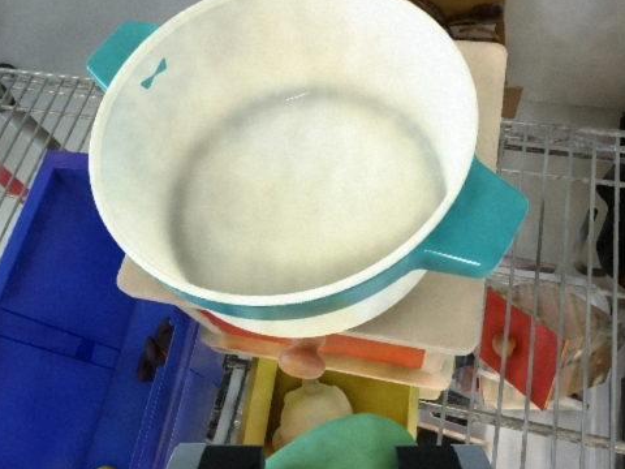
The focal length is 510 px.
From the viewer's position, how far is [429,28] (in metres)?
0.172

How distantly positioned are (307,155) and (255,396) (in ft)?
0.632

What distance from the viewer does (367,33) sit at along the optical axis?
198 mm

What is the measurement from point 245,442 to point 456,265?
0.797 feet

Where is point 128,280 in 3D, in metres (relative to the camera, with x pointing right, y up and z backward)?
(-0.078, -0.020, -0.216)

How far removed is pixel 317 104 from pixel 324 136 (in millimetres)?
18

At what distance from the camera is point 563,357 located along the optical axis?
1.680 ft

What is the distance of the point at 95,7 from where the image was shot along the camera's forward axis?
5.659ft

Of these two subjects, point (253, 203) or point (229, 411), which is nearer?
point (253, 203)

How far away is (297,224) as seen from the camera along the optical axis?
21.2cm

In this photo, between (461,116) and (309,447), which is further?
(461,116)

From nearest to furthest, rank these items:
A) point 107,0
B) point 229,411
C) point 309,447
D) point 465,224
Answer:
point 309,447
point 465,224
point 229,411
point 107,0

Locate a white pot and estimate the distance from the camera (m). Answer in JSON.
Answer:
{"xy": [300, 84], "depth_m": 0.235}

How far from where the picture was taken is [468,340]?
0.606 ft

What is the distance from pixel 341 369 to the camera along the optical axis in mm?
286

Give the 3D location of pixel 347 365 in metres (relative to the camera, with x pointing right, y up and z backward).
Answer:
(0.020, -0.075, -0.287)

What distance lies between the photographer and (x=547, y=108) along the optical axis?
51.49 inches

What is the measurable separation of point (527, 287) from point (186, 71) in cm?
53.1
